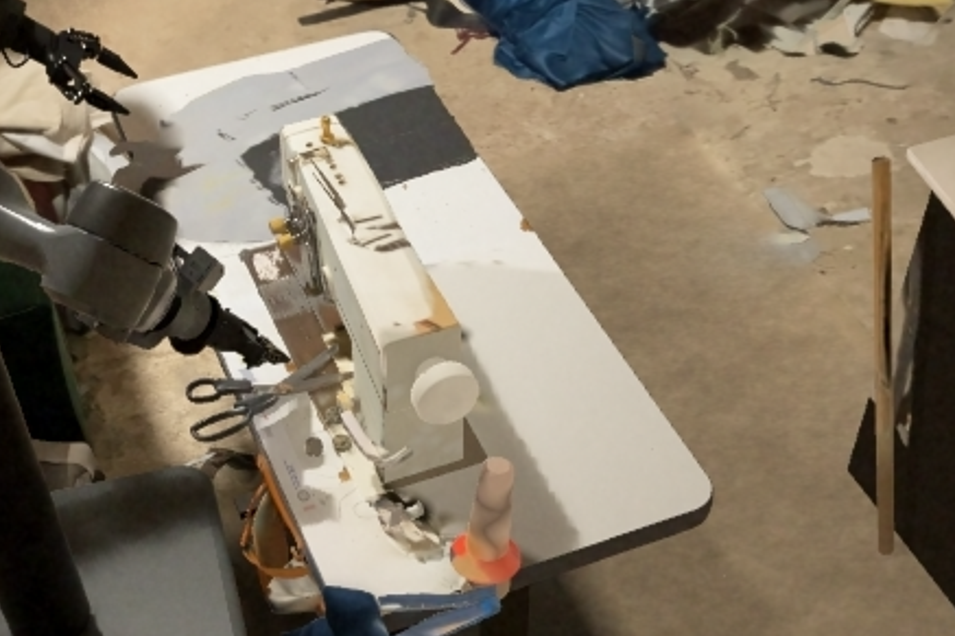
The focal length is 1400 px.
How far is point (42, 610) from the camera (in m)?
2.148
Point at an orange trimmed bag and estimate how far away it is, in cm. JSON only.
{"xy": [293, 575], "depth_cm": 177.8}
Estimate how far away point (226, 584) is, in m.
2.305
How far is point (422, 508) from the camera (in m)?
1.673
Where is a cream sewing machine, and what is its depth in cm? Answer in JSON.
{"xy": [363, 298], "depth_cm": 163.3}
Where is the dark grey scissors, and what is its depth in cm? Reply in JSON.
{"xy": [258, 401], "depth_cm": 183.7}
